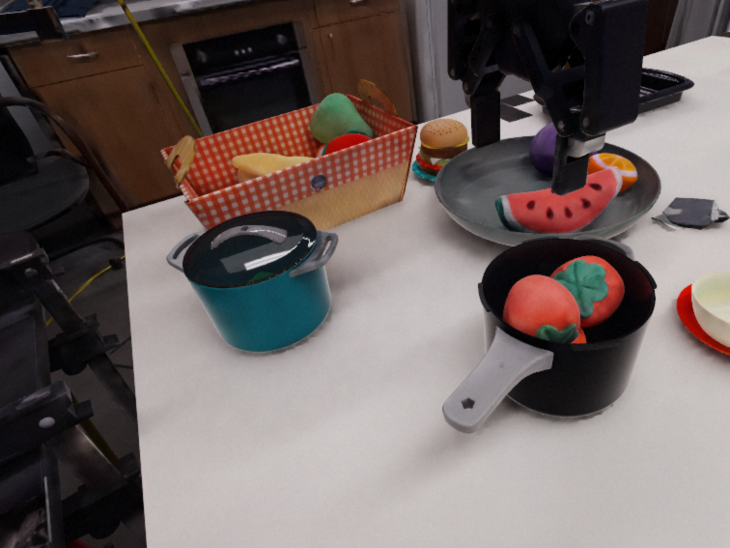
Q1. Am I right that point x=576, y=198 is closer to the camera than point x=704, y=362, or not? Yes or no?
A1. No.

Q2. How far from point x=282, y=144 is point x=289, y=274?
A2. Roughly 327 mm.

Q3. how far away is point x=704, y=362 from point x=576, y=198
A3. Roughly 193 mm.

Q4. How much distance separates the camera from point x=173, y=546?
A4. Roughly 302 mm.

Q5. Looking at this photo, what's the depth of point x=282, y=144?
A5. Roughly 649 mm.

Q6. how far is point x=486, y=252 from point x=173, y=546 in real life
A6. Roughly 362 mm.

